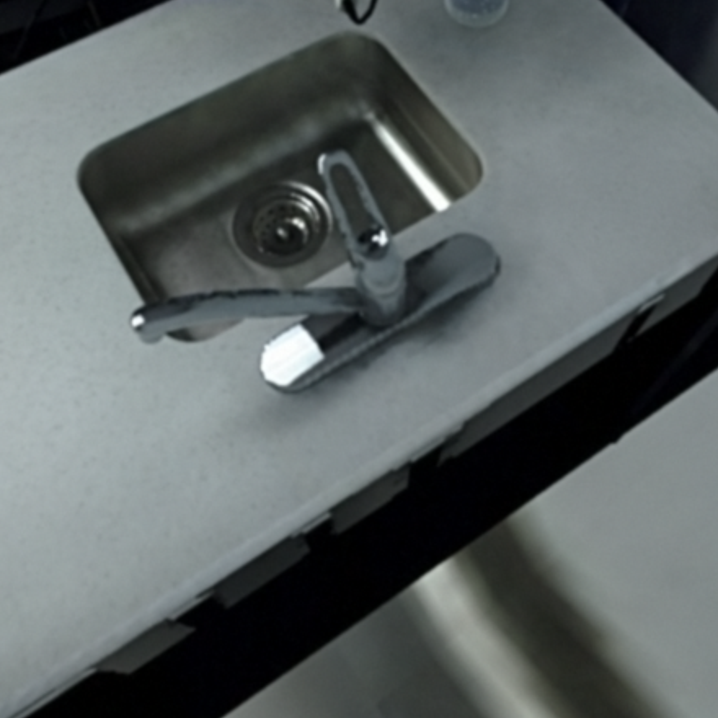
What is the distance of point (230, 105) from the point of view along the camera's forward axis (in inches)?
37.21

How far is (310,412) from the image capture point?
758mm

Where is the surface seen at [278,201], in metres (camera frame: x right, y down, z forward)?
(-0.100, -0.202, 1.023)

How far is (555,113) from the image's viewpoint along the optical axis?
0.875m

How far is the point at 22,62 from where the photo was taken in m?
1.767

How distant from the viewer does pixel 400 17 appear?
930 mm

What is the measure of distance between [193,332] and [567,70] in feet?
1.704

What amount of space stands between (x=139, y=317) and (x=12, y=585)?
0.835 ft

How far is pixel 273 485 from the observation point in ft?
2.411

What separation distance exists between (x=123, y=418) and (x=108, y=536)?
0.102 meters

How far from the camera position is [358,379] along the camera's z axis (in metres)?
0.768

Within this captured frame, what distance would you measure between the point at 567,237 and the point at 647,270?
8.4cm

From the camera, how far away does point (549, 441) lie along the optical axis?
1.634 meters

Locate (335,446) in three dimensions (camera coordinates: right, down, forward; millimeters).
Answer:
(-19, 73, 746)
